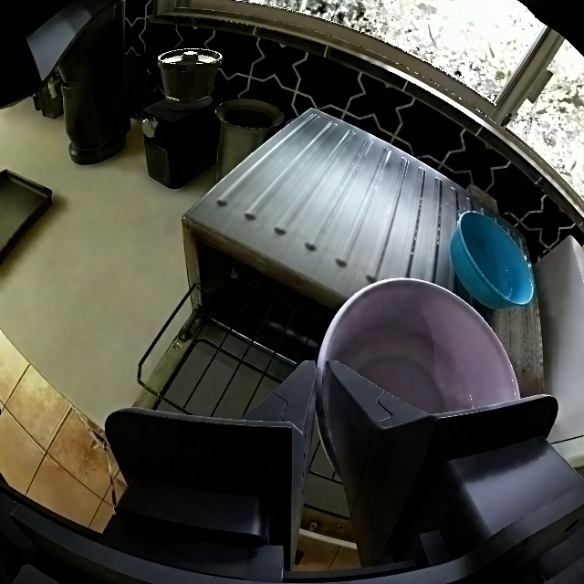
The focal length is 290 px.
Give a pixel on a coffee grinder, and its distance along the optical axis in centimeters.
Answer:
(179, 161), 51.1 centimeters

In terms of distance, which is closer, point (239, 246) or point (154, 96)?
point (239, 246)

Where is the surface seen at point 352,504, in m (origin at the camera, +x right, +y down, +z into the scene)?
(0.016, 0.057, 0.063)

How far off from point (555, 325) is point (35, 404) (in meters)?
1.863

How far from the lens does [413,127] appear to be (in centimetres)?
45.1

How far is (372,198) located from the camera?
29.3 cm

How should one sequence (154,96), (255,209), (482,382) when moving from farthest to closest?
(154,96)
(255,209)
(482,382)

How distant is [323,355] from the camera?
10.1 centimetres

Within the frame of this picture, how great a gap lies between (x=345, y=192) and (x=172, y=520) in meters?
0.299

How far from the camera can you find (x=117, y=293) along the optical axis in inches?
17.03

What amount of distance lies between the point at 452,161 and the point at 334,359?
0.524m

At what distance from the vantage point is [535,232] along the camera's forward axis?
469mm

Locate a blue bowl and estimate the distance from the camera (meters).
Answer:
(498, 265), 0.287 meters

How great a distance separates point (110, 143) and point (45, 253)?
32.3cm

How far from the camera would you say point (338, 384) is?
0.266 ft

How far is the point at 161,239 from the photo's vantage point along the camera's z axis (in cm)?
50.4

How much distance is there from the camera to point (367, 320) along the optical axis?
0.470ft

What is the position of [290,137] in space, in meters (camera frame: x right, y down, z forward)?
(-0.002, -0.187, 0.318)

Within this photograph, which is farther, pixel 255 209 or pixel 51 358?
pixel 51 358
